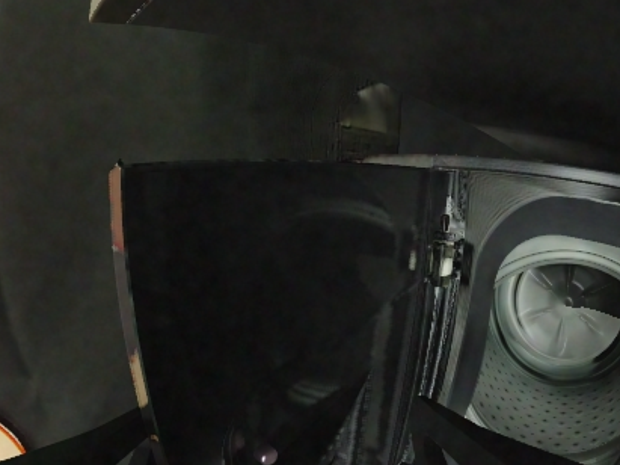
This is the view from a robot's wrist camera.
In the gripper's camera frame, the direction toward the point at (275, 6) is up.
Relative to the end effector, the dark washing machine lid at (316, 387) falls on the right.
The distance from the fingertips to the point at (386, 274) is 12.4 centimetres.
The camera is separated from the point at (275, 6) by 9.2 centimetres.
Measured along the approach axis, the fingertips are short of the dark washing machine lid by 4.8 centimetres.
